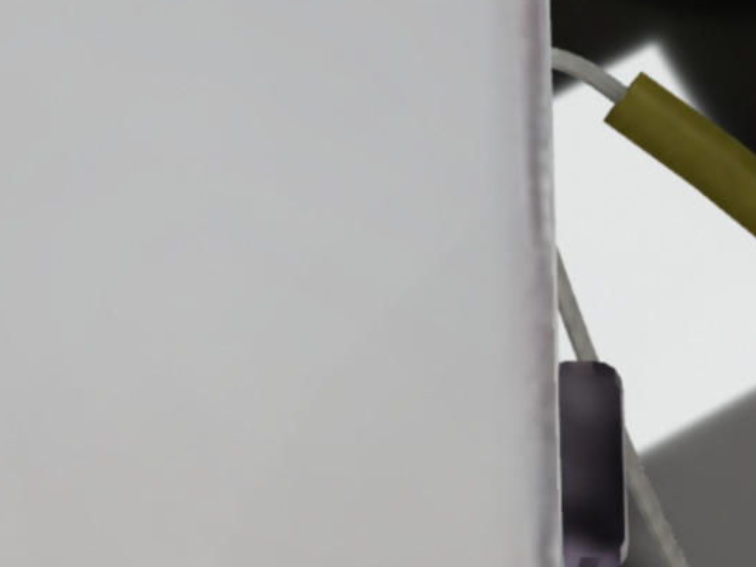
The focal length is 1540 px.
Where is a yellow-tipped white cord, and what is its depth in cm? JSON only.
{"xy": [665, 122], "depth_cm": 29.6}
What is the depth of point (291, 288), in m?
0.140
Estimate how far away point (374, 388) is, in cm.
13.9
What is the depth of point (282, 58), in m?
0.142
